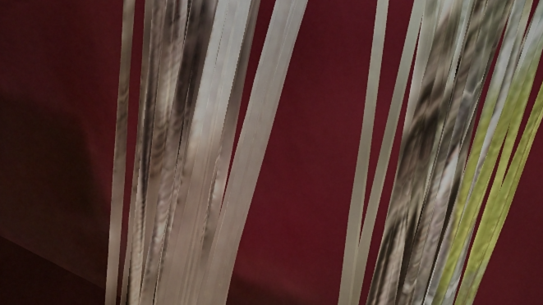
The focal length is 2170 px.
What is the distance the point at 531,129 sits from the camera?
67.3cm

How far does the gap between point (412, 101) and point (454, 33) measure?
29mm

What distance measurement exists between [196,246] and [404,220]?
0.328 ft

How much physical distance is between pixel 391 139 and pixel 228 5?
70 mm

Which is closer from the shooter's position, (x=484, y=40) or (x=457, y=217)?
(x=484, y=40)

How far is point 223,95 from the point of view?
0.745 metres

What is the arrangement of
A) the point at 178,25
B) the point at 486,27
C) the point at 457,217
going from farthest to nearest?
the point at 178,25 → the point at 457,217 → the point at 486,27

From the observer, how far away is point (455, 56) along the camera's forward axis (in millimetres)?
687

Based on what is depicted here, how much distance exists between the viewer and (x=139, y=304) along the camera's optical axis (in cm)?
81.1

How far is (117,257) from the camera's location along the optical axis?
0.811 meters

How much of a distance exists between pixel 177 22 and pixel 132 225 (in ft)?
0.292

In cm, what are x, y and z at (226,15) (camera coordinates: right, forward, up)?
(-1.5, 72.2, 4.6)

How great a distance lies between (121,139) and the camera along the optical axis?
77.8 centimetres

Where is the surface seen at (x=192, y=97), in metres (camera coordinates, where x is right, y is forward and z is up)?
(-0.027, 0.754, 0.019)

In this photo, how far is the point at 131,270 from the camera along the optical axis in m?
0.808

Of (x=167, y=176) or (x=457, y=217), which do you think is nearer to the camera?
(x=457, y=217)

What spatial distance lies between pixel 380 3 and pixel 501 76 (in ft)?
0.146

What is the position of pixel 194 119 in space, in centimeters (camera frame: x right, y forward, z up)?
(-2.7, 75.2, 1.2)

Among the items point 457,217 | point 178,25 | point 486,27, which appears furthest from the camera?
point 178,25

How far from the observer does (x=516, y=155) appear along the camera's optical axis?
681mm

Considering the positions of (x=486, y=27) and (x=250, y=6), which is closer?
(x=486, y=27)

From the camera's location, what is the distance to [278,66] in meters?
0.731

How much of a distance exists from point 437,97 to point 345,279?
92mm
